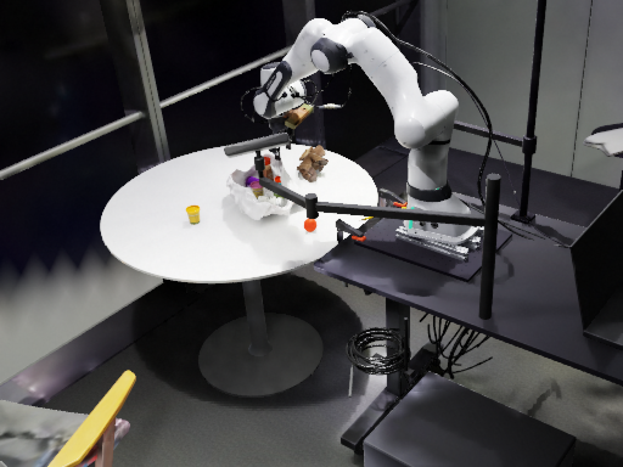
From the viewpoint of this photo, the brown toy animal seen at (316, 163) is 278 centimeters away.
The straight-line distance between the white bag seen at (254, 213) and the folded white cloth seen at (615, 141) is 182 centimeters.
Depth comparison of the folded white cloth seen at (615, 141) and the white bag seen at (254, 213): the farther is the folded white cloth.
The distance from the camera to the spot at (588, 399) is 270 centimeters.
